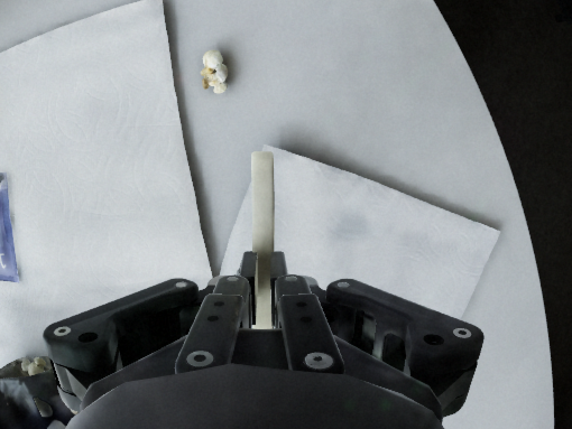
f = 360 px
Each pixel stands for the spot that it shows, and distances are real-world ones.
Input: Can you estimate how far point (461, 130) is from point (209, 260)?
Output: approx. 19.0 cm
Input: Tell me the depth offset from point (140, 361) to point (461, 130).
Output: approx. 14.4 cm
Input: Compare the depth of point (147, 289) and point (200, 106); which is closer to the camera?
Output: point (147, 289)
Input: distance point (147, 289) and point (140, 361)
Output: approx. 4.0 cm
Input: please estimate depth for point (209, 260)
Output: approx. 22.8 cm
